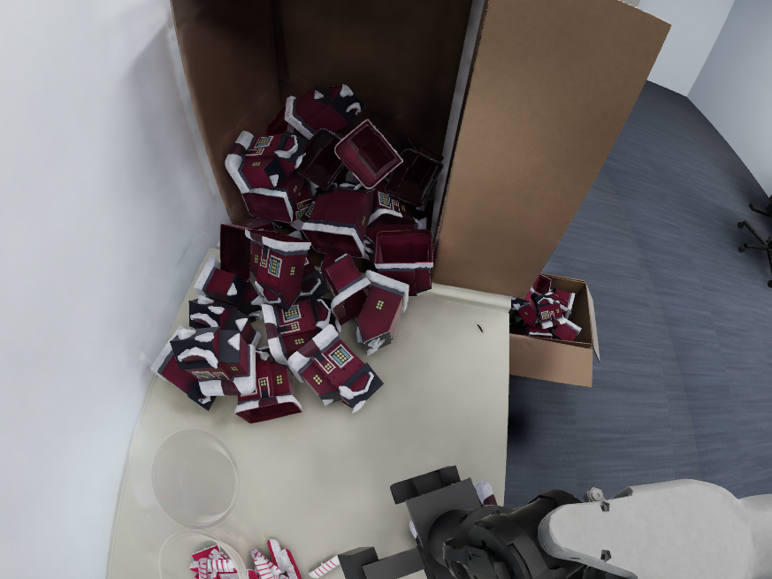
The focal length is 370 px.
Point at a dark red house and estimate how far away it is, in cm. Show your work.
Pixel: (345, 376)
Edge pixels: (306, 343), (363, 404)
Span in pixels = sqrt((363 - 306)^2 + (404 - 343)^2) = 83 px
Real span ≈ 12.1 cm
Distance from the camera = focal length * real span / span in pixels = 370 * 12.1 / 83 = 53.9 cm
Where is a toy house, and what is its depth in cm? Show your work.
Pixel: (390, 308)
Edge pixels: (371, 353), (388, 277)
Span in pixels = sqrt((388 - 371)^2 + (353 - 277)^2) = 78 px
Real span ≈ 12.1 cm
Distance from the camera = focal length * real span / span in pixels = 370 * 12.1 / 78 = 57.4 cm
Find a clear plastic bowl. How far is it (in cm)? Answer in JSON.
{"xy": [183, 487], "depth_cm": 40.7}
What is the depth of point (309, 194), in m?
0.668
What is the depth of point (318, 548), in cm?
40.3
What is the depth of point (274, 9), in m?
0.486
